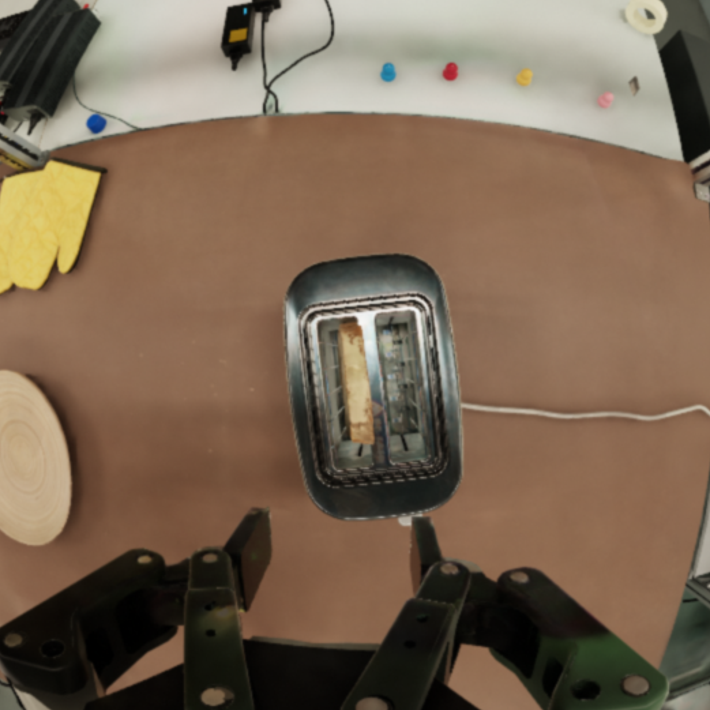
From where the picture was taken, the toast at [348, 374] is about 348 millimetres away.
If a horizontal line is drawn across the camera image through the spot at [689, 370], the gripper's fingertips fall below it.
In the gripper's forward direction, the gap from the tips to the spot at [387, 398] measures 382 millimetres.
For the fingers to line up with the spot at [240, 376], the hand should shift 174 millimetres to the left.
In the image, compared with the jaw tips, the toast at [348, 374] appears higher.
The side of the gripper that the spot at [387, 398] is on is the right.
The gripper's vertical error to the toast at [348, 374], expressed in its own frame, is 44 millimetres up.
